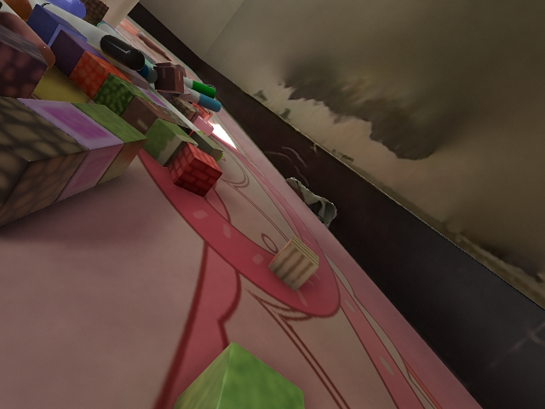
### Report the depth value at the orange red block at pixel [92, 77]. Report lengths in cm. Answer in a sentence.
The camera depth at the orange red block at pixel [92, 77] is 15.7 centimeters.

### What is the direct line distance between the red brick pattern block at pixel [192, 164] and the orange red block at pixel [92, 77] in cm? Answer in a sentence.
The orange red block at pixel [92, 77] lies at a distance from the red brick pattern block at pixel [192, 164] of about 8.4 centimeters.

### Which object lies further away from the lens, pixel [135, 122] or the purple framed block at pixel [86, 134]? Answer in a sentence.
Of pixel [135, 122] and the purple framed block at pixel [86, 134], the one farther from the camera is pixel [135, 122].

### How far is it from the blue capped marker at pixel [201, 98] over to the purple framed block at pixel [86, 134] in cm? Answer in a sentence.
The purple framed block at pixel [86, 134] lies at a distance from the blue capped marker at pixel [201, 98] of about 26.3 centimeters.

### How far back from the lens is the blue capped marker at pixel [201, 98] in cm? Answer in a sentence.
In this image, the depth of the blue capped marker at pixel [201, 98] is roughly 31.5 centimeters.

